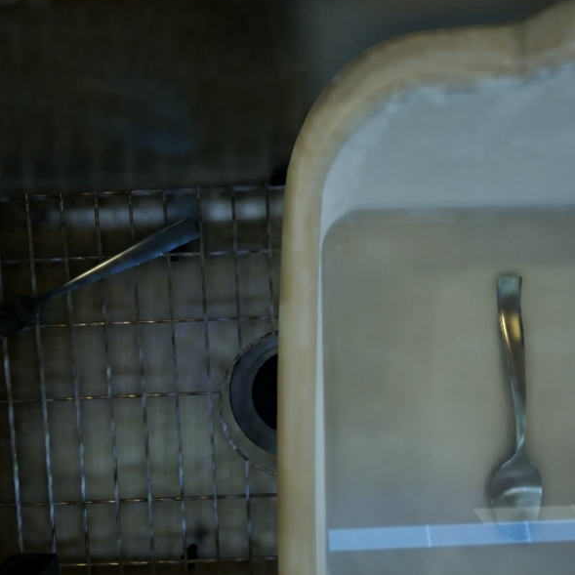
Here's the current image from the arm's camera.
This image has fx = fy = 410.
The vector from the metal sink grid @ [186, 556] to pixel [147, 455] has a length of 90 millimeters.
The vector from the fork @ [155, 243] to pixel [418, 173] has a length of 196 millimeters.
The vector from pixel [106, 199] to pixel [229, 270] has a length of 113 millimeters.
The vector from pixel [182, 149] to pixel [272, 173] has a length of 81 millimeters.
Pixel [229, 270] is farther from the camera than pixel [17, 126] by 138 millimeters.
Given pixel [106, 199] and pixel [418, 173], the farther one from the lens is pixel [106, 199].
